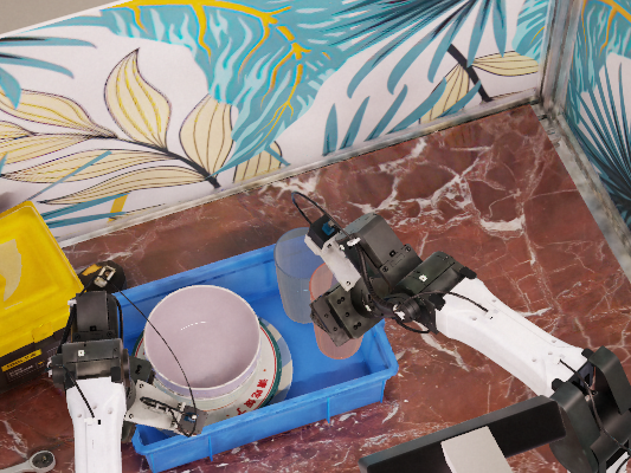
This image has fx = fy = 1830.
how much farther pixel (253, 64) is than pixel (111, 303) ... 0.4 m
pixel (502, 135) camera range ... 2.7 m
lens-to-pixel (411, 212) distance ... 2.7 m
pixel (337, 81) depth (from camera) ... 2.6 m
